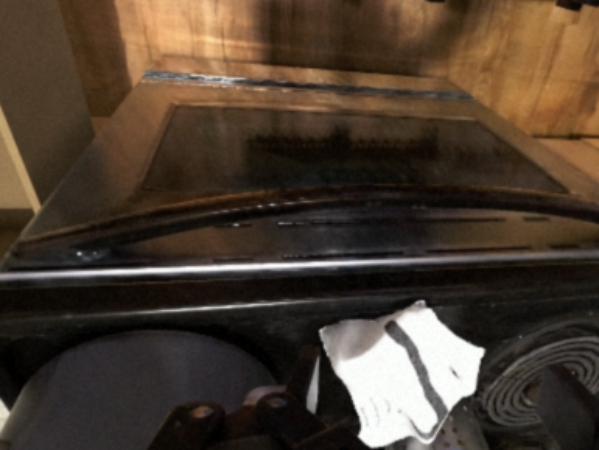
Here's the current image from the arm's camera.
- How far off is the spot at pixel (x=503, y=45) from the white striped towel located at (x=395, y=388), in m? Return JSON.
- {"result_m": 1.166}
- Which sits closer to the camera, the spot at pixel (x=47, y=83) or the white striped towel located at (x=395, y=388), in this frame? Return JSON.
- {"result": "white striped towel located at (x=395, y=388)"}
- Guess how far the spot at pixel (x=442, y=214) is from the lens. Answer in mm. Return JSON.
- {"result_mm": 485}
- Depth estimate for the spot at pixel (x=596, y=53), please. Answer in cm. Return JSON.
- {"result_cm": 116.9}
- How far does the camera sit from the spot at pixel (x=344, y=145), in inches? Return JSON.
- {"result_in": 26.1}
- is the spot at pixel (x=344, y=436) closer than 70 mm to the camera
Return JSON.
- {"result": false}
